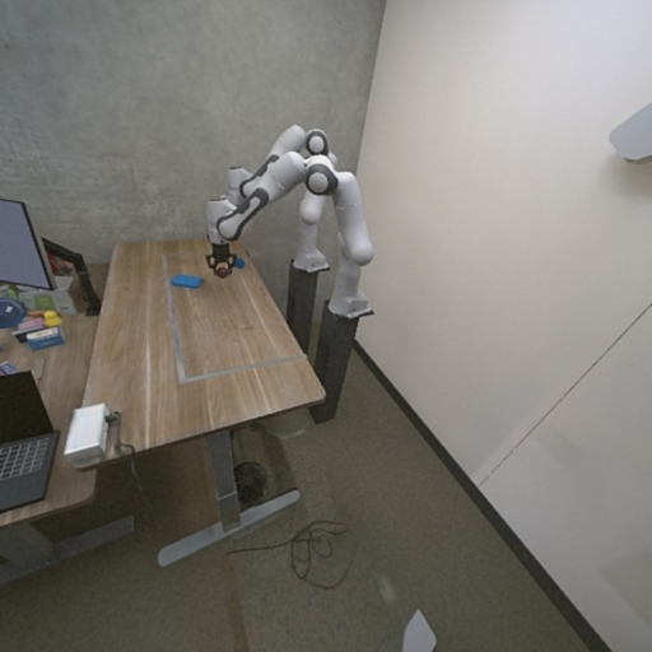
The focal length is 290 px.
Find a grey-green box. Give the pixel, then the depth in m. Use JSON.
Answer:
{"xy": [63, 297], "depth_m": 1.314}

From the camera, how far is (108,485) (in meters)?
1.473

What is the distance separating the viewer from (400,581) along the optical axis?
132.2cm

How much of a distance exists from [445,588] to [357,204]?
1739 millimetres

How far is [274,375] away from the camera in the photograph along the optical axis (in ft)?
3.486

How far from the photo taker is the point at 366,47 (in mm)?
1710

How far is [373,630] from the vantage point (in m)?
1.182

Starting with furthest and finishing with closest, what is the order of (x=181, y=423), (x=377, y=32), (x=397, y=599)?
(x=377, y=32), (x=397, y=599), (x=181, y=423)

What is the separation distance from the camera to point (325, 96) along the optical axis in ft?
5.803

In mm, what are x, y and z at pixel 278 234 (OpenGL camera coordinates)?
(-357, 680, -2158)

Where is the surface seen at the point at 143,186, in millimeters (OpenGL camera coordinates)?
(-1045, 797, -1651)

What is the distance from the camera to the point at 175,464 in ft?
5.251

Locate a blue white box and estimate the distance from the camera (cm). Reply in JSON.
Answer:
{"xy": [51, 338], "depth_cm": 118.3}

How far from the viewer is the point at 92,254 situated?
68.35 inches

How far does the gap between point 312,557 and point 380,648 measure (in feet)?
1.306

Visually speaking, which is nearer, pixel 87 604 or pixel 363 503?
pixel 87 604

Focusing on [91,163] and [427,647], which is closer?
[427,647]

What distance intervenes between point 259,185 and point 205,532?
5.050 feet

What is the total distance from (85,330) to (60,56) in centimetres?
120.3
